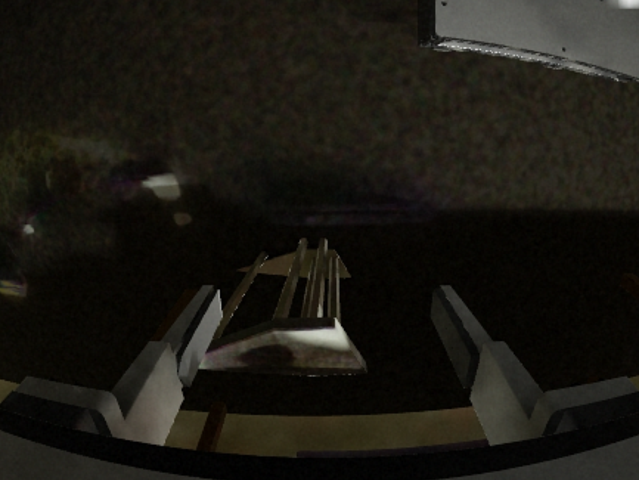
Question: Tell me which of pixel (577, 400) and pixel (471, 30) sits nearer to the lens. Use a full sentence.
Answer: Of pixel (577, 400) and pixel (471, 30), the shallower in depth is pixel (577, 400).

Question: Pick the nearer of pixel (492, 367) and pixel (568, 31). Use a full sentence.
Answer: Measured from the camera, the closer of pixel (492, 367) and pixel (568, 31) is pixel (492, 367).

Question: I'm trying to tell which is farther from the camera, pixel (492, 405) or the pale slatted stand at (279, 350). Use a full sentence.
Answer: Of pixel (492, 405) and the pale slatted stand at (279, 350), the one with the larger depth is the pale slatted stand at (279, 350).

